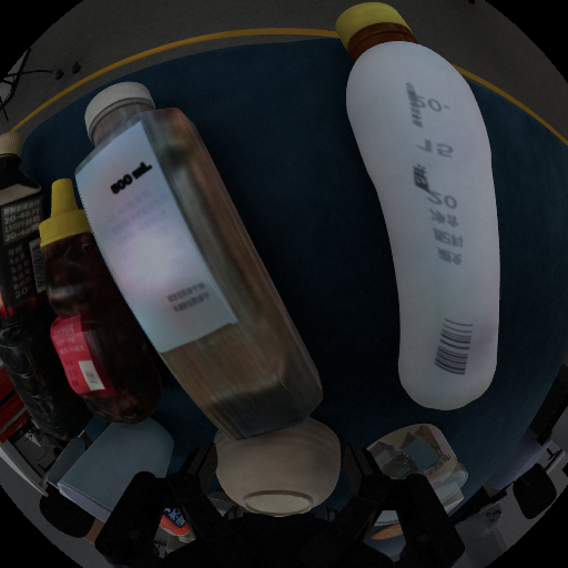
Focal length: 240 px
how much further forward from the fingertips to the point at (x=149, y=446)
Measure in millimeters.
10 mm.
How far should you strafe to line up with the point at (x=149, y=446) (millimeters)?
108 mm to the left.
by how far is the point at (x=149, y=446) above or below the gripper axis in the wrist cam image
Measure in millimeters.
20 mm down.
